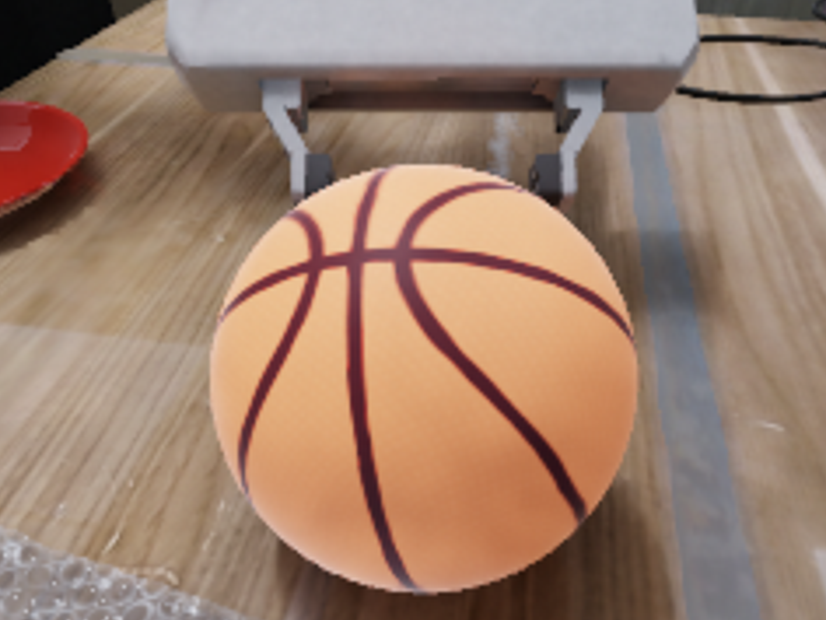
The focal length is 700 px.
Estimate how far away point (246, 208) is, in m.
0.390
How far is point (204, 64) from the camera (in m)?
0.260
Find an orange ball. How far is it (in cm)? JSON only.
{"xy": [442, 366], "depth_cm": 14.2}
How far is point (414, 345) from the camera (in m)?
0.143
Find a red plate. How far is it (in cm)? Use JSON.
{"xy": [22, 155], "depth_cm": 43.0}
